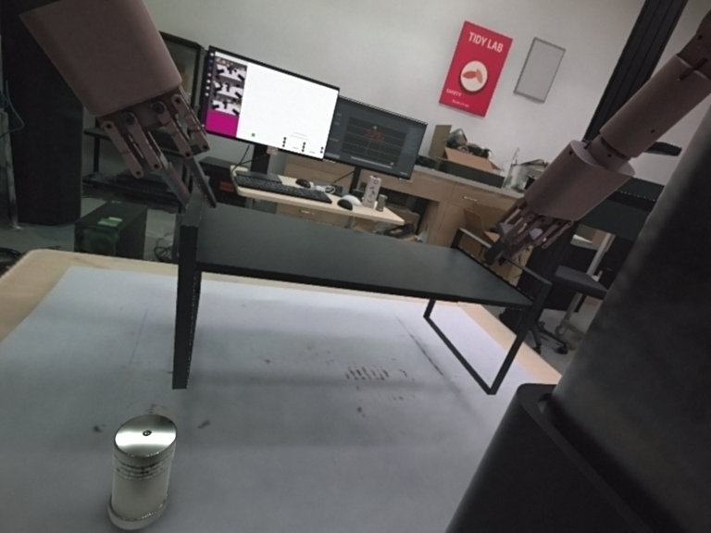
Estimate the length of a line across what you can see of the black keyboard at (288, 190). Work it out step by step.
Actual span ≈ 43.3 cm
Endpoints: (235, 180), (331, 199)
Span in the image = √((331 - 235)² + (199 - 180)²) = 98 px
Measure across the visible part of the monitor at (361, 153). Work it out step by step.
Actual span ≈ 50.7 cm
Endpoints: (327, 142), (412, 169)
Span in the image = √((412 - 327)² + (169 - 142)²) = 89 px
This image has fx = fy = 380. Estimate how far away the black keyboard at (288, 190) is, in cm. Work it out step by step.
Depth = focal length · actual span / span in the image = 380 · 43.3 / 98 = 167.9 cm
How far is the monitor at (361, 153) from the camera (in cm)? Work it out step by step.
Depth = focal length · actual span / span in the image = 380 · 50.7 / 89 = 216.5 cm
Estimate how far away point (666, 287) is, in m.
0.11
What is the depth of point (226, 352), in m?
0.53
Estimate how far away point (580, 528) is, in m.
0.12
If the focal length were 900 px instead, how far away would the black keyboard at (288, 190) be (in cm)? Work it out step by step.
Depth = focal length · actual span / span in the image = 900 · 43.3 / 98 = 397.7 cm
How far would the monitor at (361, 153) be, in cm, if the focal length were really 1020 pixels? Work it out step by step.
Depth = focal length · actual span / span in the image = 1020 · 50.7 / 89 = 581.1 cm
